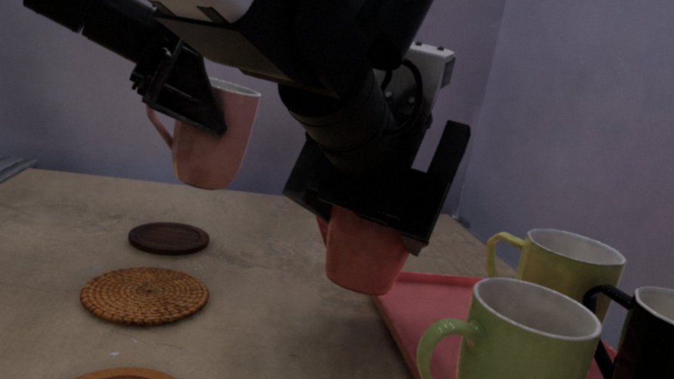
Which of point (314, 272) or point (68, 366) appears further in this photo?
point (314, 272)

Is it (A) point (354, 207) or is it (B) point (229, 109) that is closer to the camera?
(A) point (354, 207)

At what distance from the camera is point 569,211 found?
666mm

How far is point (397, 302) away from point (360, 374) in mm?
137

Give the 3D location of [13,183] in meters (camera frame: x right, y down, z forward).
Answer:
(-0.447, -0.008, 0.708)

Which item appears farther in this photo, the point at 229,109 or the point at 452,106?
the point at 452,106

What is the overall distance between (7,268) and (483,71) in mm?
784

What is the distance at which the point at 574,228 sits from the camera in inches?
25.66

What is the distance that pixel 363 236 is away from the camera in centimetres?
42.4

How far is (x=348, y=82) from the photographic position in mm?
267

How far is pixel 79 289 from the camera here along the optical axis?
0.47 meters

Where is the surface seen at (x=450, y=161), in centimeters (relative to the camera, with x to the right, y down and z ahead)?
(8.9, -2.2, 39.3)

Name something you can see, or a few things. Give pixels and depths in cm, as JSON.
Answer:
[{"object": "dark brown coaster", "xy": [169, 241], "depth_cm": 58.7}, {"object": "large woven tan coaster", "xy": [133, 304], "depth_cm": 44.3}, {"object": "light green cup", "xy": [510, 332], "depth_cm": 30.0}]

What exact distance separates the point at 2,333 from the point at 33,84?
549 millimetres

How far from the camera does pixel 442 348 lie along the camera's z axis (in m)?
0.46

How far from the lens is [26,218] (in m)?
0.60

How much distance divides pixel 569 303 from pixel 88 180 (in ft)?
2.29

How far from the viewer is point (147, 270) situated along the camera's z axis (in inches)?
20.07
